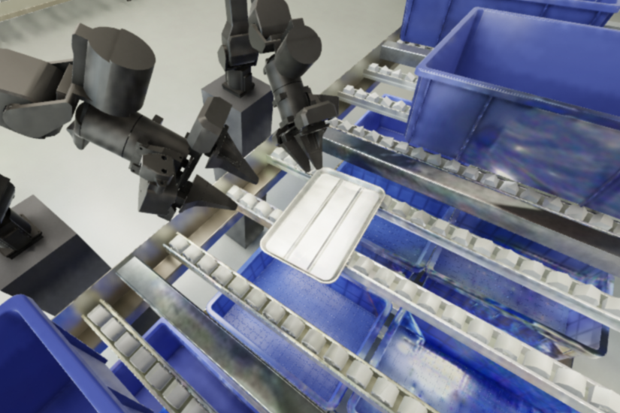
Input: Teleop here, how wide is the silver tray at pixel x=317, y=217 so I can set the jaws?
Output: Looks like 15.2 centimetres.
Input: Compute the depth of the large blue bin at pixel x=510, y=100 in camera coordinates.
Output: Looks like 51.5 centimetres.
